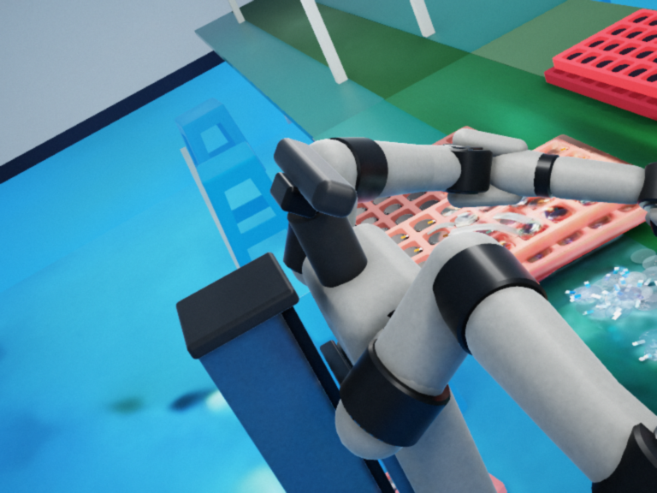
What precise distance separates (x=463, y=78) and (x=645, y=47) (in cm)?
62.9

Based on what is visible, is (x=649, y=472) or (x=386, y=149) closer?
(x=649, y=472)

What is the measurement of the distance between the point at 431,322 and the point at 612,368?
62.9 cm

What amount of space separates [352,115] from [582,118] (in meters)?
0.884

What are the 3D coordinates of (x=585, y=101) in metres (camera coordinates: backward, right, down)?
(-1.986, 0.672, -0.379)

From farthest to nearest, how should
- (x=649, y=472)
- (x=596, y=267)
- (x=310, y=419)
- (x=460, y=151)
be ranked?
(x=596, y=267) → (x=460, y=151) → (x=310, y=419) → (x=649, y=472)

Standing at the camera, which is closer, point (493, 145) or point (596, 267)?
point (493, 145)

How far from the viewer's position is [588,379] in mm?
562

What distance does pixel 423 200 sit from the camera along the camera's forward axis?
1.788 meters

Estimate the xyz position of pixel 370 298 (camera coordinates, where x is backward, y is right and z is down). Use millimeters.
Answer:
(-795, 44, 54)

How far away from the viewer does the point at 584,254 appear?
1466 mm

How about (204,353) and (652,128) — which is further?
(652,128)

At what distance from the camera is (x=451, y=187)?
3.646 ft

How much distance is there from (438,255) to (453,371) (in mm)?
116

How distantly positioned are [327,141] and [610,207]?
72.0 cm

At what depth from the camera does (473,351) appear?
0.645 metres

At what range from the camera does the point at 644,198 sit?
101.1cm

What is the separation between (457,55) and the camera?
8.737ft

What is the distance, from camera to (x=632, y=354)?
121.0cm

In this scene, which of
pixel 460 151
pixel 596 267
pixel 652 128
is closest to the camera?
pixel 460 151

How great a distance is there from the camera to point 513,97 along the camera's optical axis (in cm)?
218.9

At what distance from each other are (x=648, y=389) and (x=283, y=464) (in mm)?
595

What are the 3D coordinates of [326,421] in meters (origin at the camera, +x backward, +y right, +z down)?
(-0.874, -0.002, 0.201)
